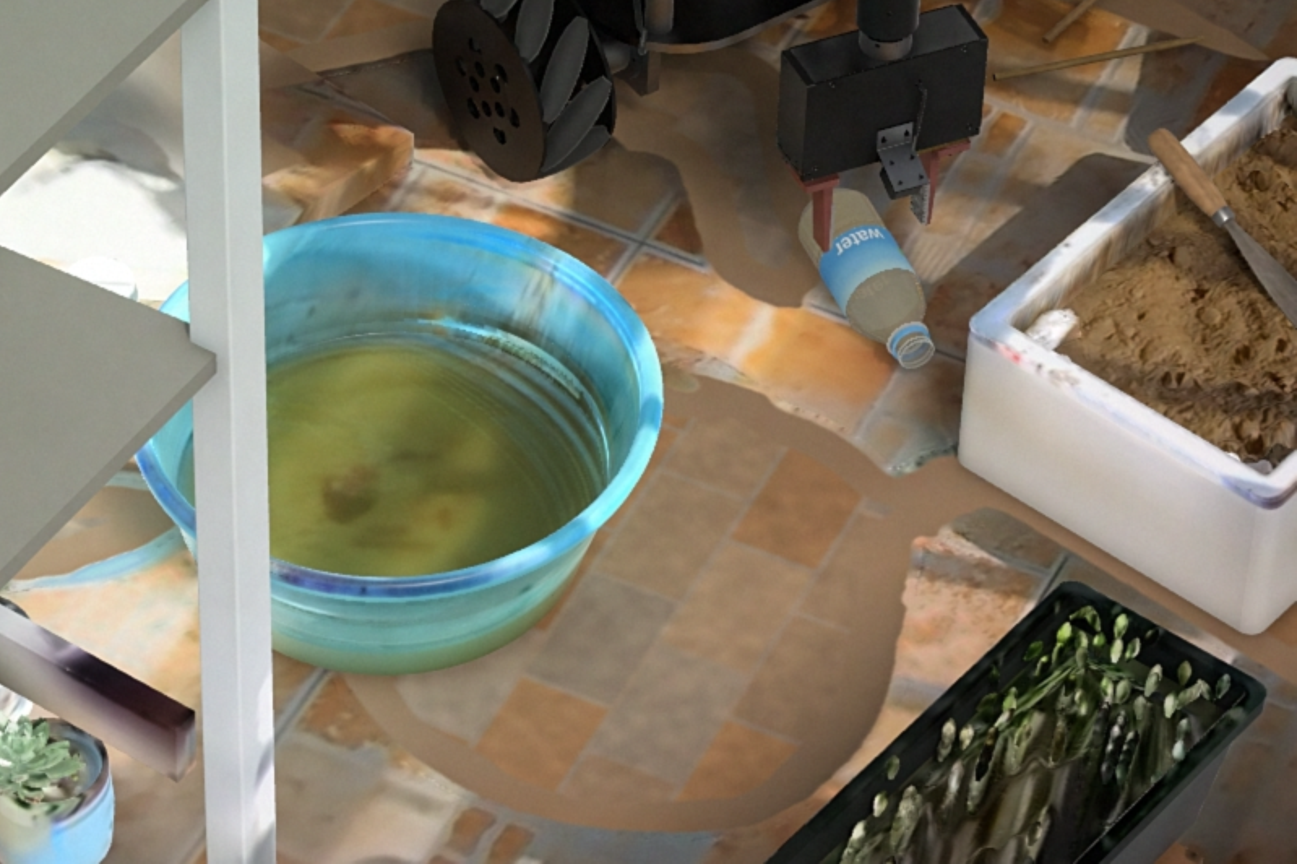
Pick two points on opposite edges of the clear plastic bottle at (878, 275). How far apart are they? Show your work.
Physical span ~ 5.8 cm
Endpoints: (836, 301), (905, 259)
Span in the image = sqrt((905 - 836)**2 + (301 - 259)**2) = 81 px
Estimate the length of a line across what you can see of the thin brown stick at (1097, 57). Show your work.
Physical span ~ 16.8 cm
Endpoints: (993, 77), (1204, 37)
Span in the image = sqrt((1204 - 993)**2 + (77 - 37)**2) = 215 px
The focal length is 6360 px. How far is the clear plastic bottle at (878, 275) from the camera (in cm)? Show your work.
Distance from the camera = focal length * physical span / span in the image = 6360 * 5.8 / 81 = 455.4 cm
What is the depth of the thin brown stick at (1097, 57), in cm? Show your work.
Distance from the camera = focal length * physical span / span in the image = 6360 * 16.8 / 215 = 497.0 cm
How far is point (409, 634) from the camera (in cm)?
426.8
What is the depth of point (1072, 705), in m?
3.987
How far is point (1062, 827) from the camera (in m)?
3.931
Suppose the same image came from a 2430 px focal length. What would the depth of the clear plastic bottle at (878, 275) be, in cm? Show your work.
Distance from the camera = focal length * physical span / span in the image = 2430 * 5.8 / 81 = 174.0 cm
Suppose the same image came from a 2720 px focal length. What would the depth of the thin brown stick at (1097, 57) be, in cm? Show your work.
Distance from the camera = focal length * physical span / span in the image = 2720 * 16.8 / 215 = 212.5 cm
